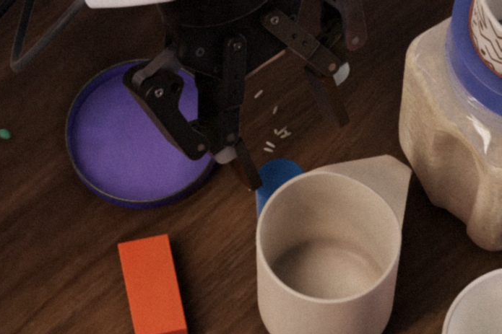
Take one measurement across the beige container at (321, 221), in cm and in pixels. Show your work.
Physical span ≈ 7.8 cm
Edges: (256, 243), (398, 264)
Apparent span = √((398 - 256)² + (264 - 243)²) = 144 px
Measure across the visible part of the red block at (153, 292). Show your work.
Physical span ≈ 3.0 cm
Edges: (127, 298), (179, 288)
Apparent span = √((179 - 127)² + (298 - 288)²) = 53 px
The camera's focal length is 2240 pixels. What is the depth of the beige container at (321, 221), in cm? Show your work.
Depth = focal length · physical span / apparent span = 2240 · 7.8 / 144 = 121.3 cm
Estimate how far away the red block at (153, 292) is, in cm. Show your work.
Depth = focal length · physical span / apparent span = 2240 · 3.0 / 53 = 126.8 cm
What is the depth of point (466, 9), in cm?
118.9
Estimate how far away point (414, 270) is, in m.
1.324
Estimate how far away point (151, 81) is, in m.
1.179
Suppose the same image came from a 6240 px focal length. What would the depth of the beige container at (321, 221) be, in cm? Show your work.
Depth = focal length · physical span / apparent span = 6240 · 7.8 / 144 = 338.0 cm
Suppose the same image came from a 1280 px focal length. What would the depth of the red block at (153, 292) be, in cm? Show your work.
Depth = focal length · physical span / apparent span = 1280 · 3.0 / 53 = 72.5 cm
